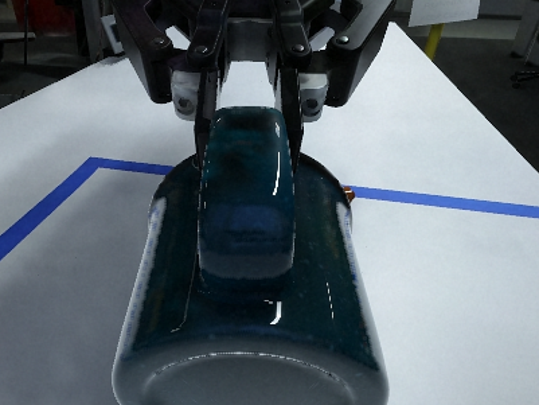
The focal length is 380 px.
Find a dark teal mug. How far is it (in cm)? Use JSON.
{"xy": [199, 359], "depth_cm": 11.6}
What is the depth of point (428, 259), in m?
0.31
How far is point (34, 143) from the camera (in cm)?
51.1
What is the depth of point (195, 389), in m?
0.13
